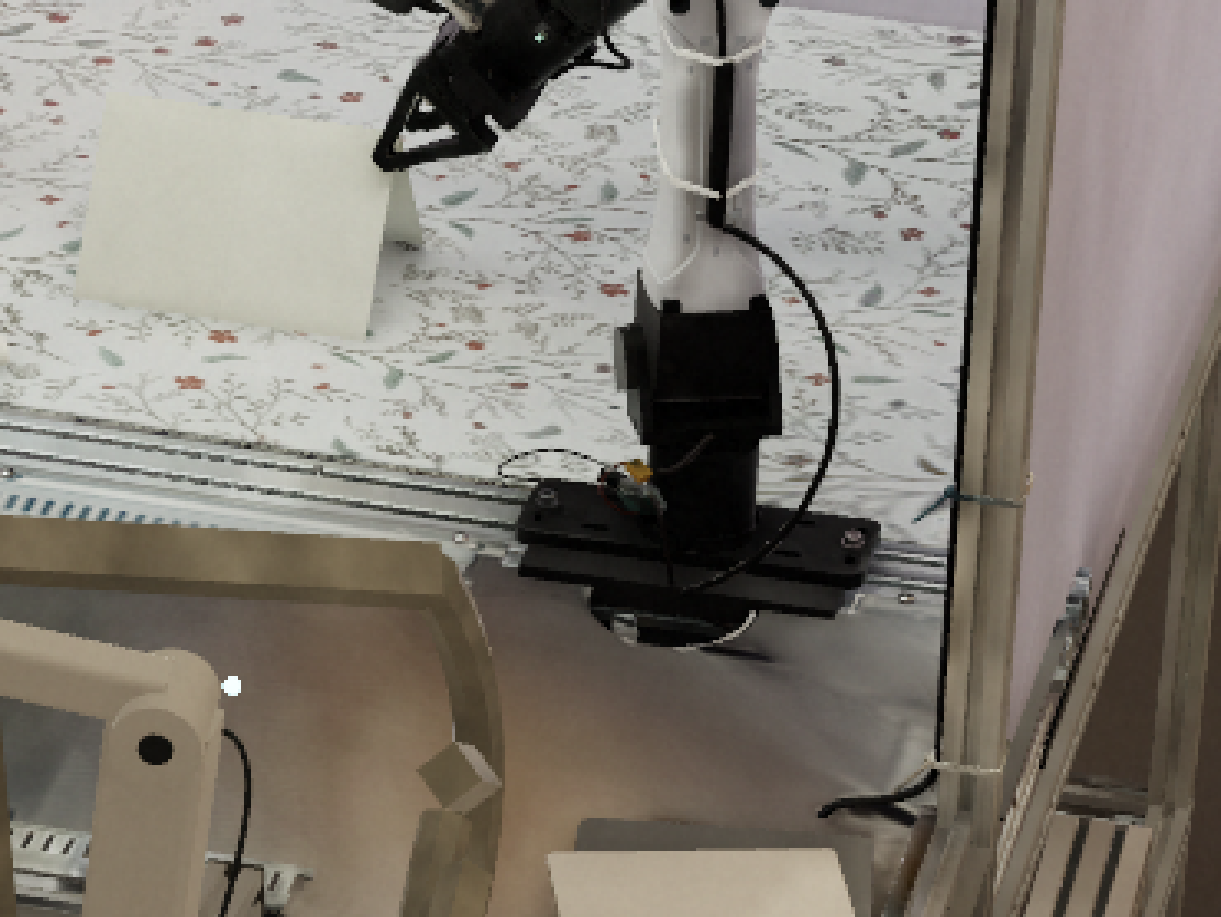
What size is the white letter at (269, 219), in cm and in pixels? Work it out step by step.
Actual span ≈ 22.2 cm
Edge pixels: (89, 193), (425, 243)
Apparent span = √((425 − 89)² + (243 − 193)²) = 340 px
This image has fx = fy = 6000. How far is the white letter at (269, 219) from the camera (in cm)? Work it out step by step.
Distance = focal length × actual span ÷ apparent span = 6000 × 22.2 ÷ 340 = 391.8 cm
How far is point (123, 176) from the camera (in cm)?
369.8
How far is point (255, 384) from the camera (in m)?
3.609
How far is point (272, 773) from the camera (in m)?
3.225
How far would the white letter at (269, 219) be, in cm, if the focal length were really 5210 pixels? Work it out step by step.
Distance = focal length × actual span ÷ apparent span = 5210 × 22.2 ÷ 340 = 340.2 cm
